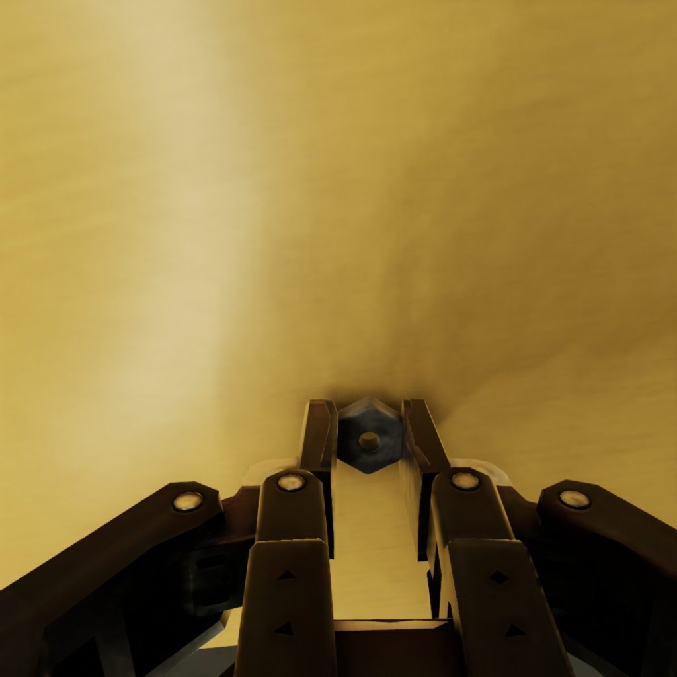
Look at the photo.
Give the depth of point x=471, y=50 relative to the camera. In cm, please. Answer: Around 13.4 cm
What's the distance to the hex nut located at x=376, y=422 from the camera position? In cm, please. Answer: Around 14.6 cm
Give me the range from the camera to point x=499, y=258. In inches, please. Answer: Around 5.9 in
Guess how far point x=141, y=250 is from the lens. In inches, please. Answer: Around 5.9 in
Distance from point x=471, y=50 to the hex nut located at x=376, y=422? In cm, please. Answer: Around 9.2 cm
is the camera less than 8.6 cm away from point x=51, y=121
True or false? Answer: False
